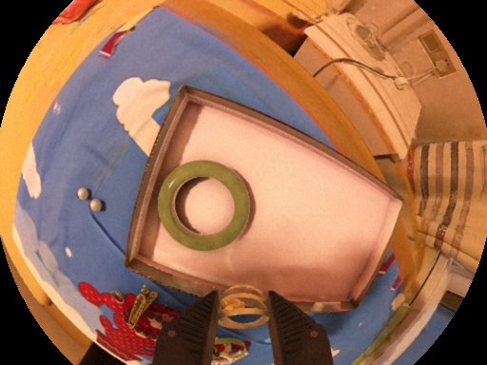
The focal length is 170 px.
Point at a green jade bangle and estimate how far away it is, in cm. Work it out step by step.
Pixel: (220, 172)
Edge pixels: (157, 205), (250, 205)
Size in pixels = 250 - 157 = 93 px
True size ~ 8.1 cm
Depth = focal length * true size / size in pixels = 170 * 8.1 / 93 = 14.8 cm
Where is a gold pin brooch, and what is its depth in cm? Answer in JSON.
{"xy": [146, 305], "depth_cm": 14.8}
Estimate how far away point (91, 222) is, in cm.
14.1
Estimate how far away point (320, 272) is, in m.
0.179
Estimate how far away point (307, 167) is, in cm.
16.9
